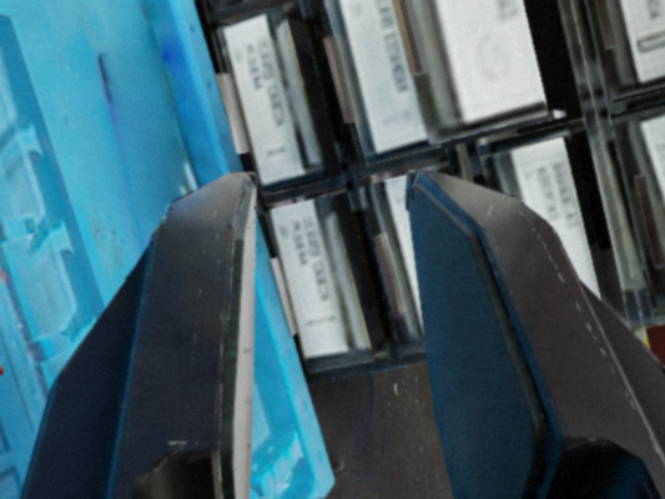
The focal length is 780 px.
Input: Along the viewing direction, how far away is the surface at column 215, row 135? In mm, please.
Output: 203 mm.
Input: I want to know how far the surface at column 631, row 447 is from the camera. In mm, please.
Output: 54 mm.
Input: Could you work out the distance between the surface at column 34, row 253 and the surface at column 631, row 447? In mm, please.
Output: 119 mm.
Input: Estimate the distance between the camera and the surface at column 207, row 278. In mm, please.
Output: 66 mm.
